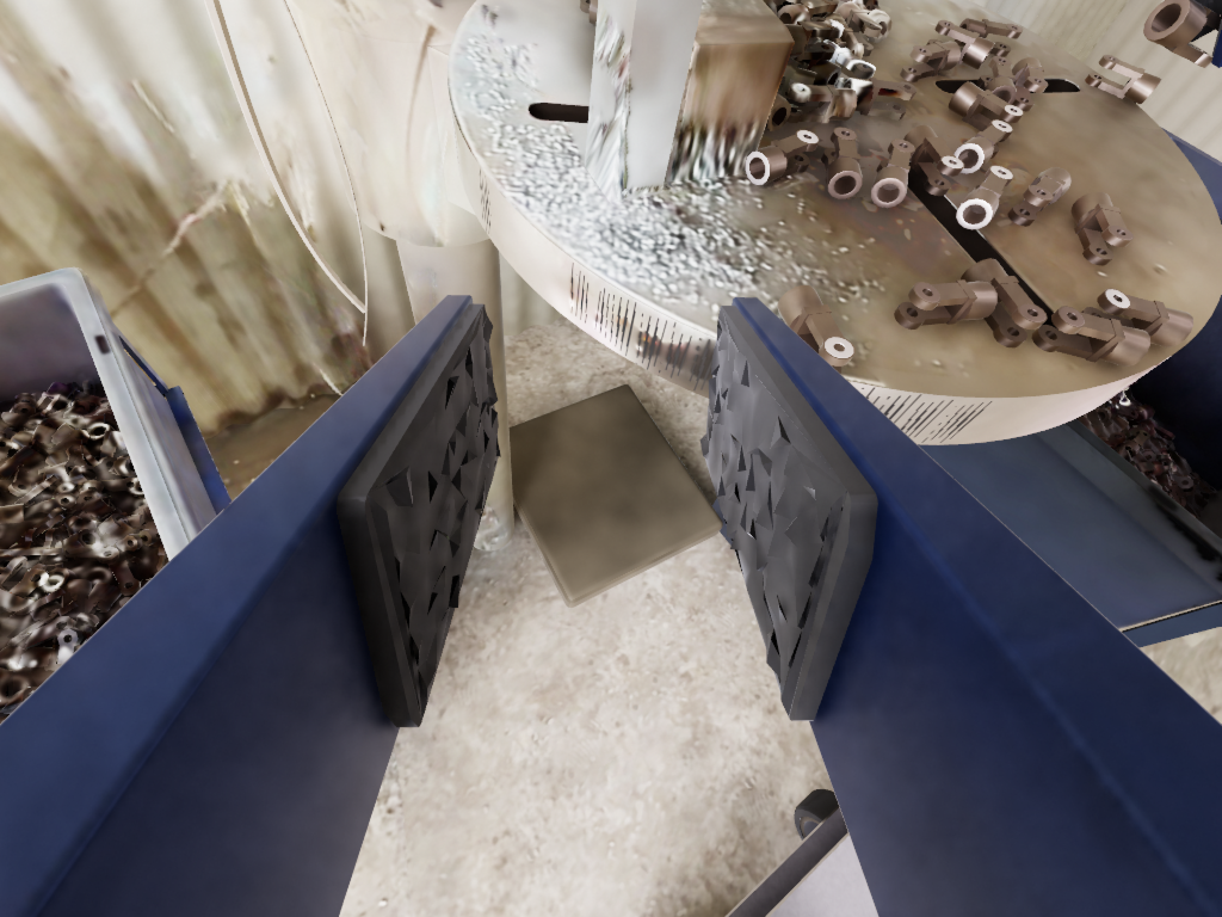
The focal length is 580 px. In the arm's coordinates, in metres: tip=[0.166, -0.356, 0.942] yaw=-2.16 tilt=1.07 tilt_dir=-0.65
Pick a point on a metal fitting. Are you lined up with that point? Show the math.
Metal fitting: at (1176, 25)
Where the gripper would land if it went straight down: (537, 764)
Gap right in the image ≈ 0.200 m
Gap up in the image ≈ 0.170 m
Image right, in the arm's axes = (cos(yaw), sin(yaw)) = (cos(-2.16), sin(-2.16)) = (-0.556, -0.831)
Image up, in the arm's axes = (-sin(yaw), cos(yaw)) = (0.831, -0.556)
Move = gap right × image right + gap up × image up = 0.200 × (-0.556, -0.831) + 0.170 × (0.831, -0.556) = (0.030, -0.261) m
New position = tip + move = (0.166, -0.356) + (0.030, -0.261) = (0.196, -0.617) m
Length of the move = √(0.030² + (-0.261)²) = 0.263 m
Lined up (within 0.02 m)? 0.263 ≥ 0.02, so no
